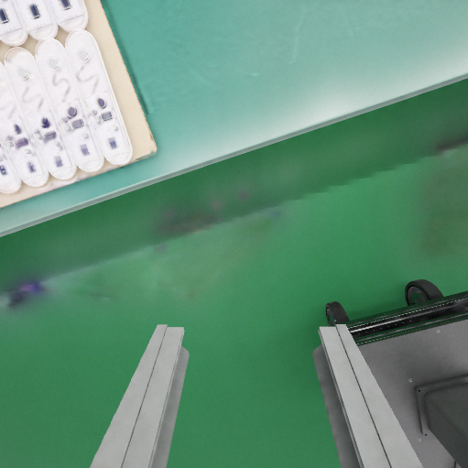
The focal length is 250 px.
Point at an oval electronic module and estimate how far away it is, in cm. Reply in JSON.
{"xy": [57, 64], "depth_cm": 28.1}
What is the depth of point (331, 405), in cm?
10.2
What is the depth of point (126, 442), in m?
0.076
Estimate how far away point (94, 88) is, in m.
0.287
